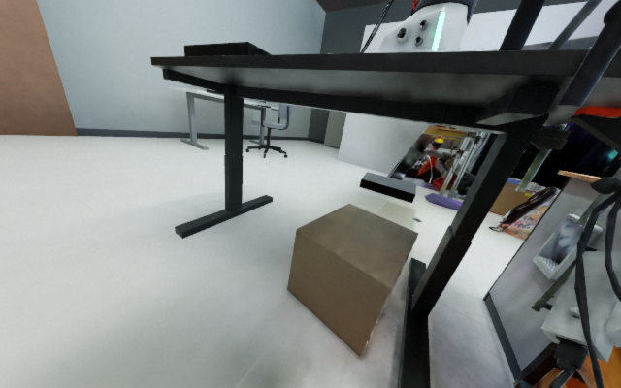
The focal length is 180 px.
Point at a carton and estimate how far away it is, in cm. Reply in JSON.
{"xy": [333, 272], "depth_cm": 51.1}
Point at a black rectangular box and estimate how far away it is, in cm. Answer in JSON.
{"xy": [397, 187], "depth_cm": 191.9}
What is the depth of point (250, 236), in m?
0.929
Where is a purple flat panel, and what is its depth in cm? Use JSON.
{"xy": [456, 208], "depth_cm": 182.6}
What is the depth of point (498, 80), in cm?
24.7
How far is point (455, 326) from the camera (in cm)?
64.7
